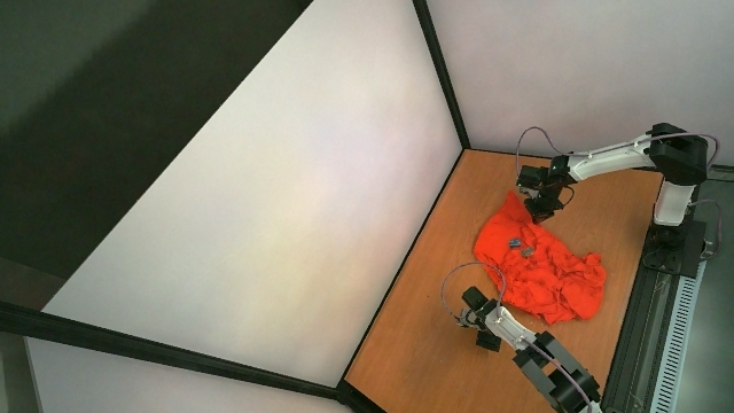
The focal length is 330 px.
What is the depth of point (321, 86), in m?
0.867
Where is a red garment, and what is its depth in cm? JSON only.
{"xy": [562, 295], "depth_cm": 101.6}
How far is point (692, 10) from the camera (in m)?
0.763
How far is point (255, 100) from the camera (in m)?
0.736
